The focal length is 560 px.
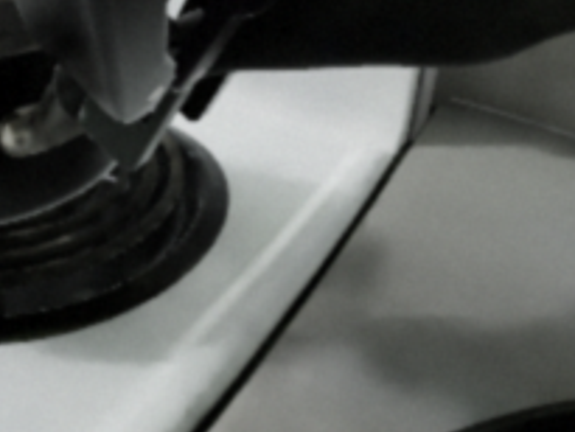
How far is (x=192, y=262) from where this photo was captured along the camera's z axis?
25.2 centimetres

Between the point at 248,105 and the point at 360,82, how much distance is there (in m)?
0.086

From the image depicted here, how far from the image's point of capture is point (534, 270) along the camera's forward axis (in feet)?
0.881

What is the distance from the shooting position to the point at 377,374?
0.672 ft

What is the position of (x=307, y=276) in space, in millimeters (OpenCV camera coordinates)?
(9, 26, 244)

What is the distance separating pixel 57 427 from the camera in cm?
17.0

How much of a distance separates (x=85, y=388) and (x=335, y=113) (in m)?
0.259

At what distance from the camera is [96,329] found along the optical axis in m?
0.211

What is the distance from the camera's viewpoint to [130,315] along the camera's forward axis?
0.220m

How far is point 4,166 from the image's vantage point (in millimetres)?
168

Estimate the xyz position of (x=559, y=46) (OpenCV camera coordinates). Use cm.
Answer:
(21.9, -13.0, 39.8)

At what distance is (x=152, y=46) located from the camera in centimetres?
7.7

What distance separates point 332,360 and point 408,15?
0.491 ft

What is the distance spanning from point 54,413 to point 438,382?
0.458ft

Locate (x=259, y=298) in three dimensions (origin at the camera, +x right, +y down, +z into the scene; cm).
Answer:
(-1.1, 3.3, 22.0)

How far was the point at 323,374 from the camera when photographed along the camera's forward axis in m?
0.202
